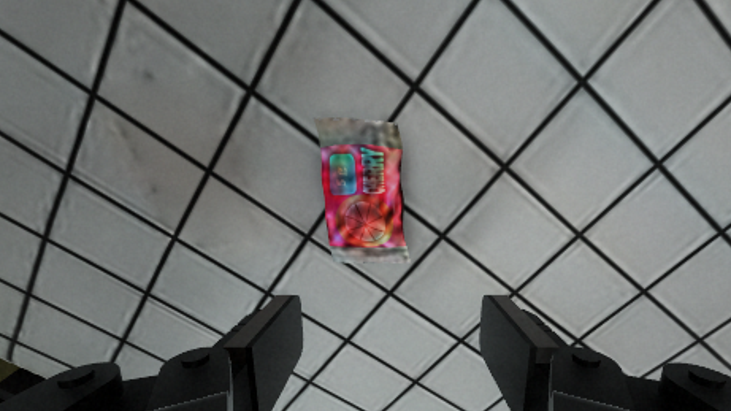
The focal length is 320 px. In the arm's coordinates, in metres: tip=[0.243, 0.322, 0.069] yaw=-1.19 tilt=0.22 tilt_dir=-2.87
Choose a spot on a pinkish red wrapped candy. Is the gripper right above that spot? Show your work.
Pinkish red wrapped candy: pixel (368, 216)
Spot straight below the gripper: (393, 263)
Error right in the picture ≈ -0.010 m
Error up in the picture ≈ 0.024 m
Picture right, in the arm's axes = (cos(yaw), sin(yaw)) = (cos(-1.19), sin(-1.19)) = (0.372, -0.928)
Picture up, in the arm's axes = (-sin(yaw), cos(yaw)) = (0.928, 0.372)
Move = error right × picture right + error up × picture up = -0.010 × (0.372, -0.928) + 0.024 × (0.928, 0.372) = (0.019, 0.018) m
Goal = tip + move = (0.243, 0.322) + (0.019, 0.018) = (0.262, 0.340) m
Distance to move = √(0.019² + 0.018²) = 0.026 m
Lined up (within 0.02 m)? 0.026 ≥ 0.02, so no
